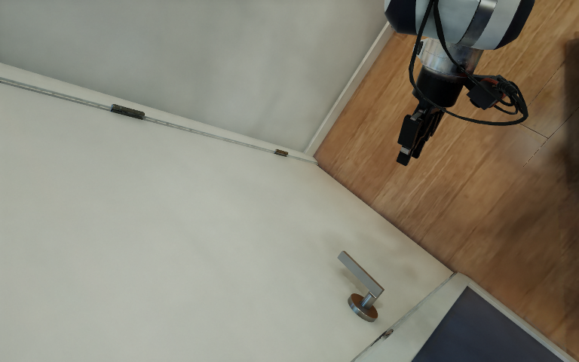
> Can you tell how far the surface at <407, 136> is from the camera? Give it in meters. Leave out the unit.
0.63
> Which sits in front relative to the camera, the surface at <494, 194> or the surface at <215, 108>?
surface at <215, 108>
> Find the depth of the surface at <251, 99>. Give it in meters. Leave out the unit.
1.36
> I need to know which of the surface at <454, 210> and the surface at <222, 49> is farther from the camera.
surface at <454, 210>
> Is the surface at <490, 308> at less than 0.73 m from the camera?
nope
